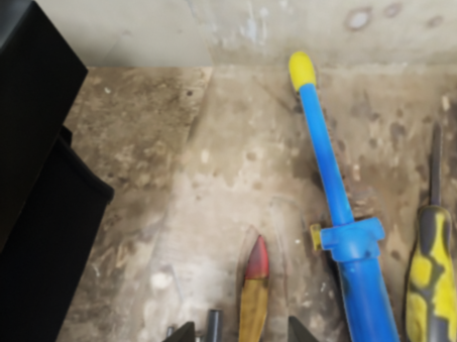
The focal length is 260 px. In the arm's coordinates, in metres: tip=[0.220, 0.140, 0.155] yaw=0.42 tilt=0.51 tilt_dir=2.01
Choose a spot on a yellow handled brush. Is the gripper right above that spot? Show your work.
Yellow handled brush: at (254, 324)
Where the gripper would land: (247, 310)
Gap right in the picture ≈ 0.004 m
Gap up in the picture ≈ -0.007 m
Picture right, in the arm's axes = (cos(yaw), sin(yaw)) = (cos(0.42), sin(0.42)) = (0.913, 0.408)
Picture up, in the arm's axes = (-sin(yaw), cos(yaw)) = (-0.408, 0.913)
Move = gap right × picture right + gap up × picture up = 0.004 × (0.913, 0.408) + (-0.007) × (-0.408, 0.913) = (0.007, -0.005) m
New position = tip + move = (0.220, 0.140) + (0.007, -0.005) = (0.227, 0.135) m
Distance to move = √(0.007² + (-0.005)²) = 0.009 m
Lined up (within 0.02 m)? 0.009 < 0.02, so yes
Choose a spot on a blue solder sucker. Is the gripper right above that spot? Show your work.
Blue solder sucker: at (349, 240)
Where the gripper would land: (247, 310)
Gap right in the picture ≈ 0.063 m
Gap up in the picture ≈ 0.042 m
Picture right, in the arm's axes = (cos(yaw), sin(yaw)) = (cos(0.42), sin(0.42)) = (0.913, 0.408)
Picture up, in the arm's axes = (-sin(yaw), cos(yaw)) = (-0.408, 0.913)
Move = gap right × picture right + gap up × picture up = 0.063 × (0.913, 0.408) + 0.042 × (-0.408, 0.913) = (0.040, 0.064) m
New position = tip + move = (0.220, 0.140) + (0.040, 0.064) = (0.260, 0.204) m
Distance to move = √(0.040² + 0.064²) = 0.075 m
Lined up (within 0.02 m)? 0.075 ≥ 0.02, so no
